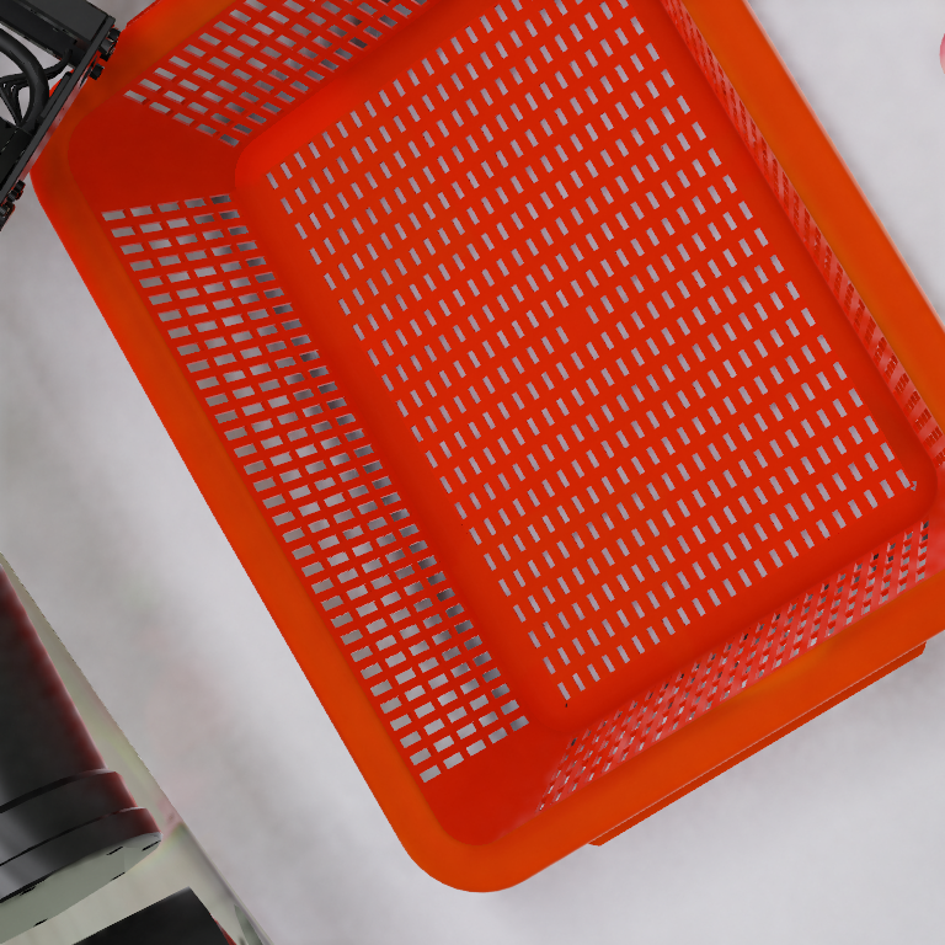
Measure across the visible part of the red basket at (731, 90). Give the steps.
True size: about 25.7 cm
Opposite edges: (214, 516), (842, 157)
Size in pixels = sqrt((842 - 214)^2 + (516 - 157)^2) = 723 px
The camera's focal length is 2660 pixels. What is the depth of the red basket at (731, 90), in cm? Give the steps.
Depth = focal length * true size / size in pixels = 2660 * 25.7 / 723 = 94.6 cm
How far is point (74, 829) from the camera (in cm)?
74.6
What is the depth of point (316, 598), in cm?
94.9
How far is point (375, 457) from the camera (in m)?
1.026
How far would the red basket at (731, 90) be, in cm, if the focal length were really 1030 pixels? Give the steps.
Depth = focal length * true size / size in pixels = 1030 * 25.7 / 723 = 36.6 cm
